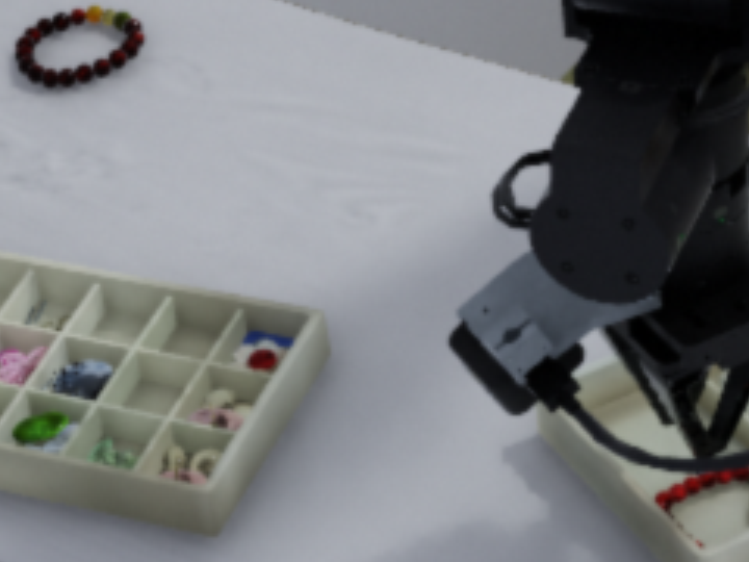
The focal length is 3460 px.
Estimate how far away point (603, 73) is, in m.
1.342
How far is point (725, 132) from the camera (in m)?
1.373
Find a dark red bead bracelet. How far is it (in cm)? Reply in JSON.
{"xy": [85, 70], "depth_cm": 184.8}
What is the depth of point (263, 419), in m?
1.576
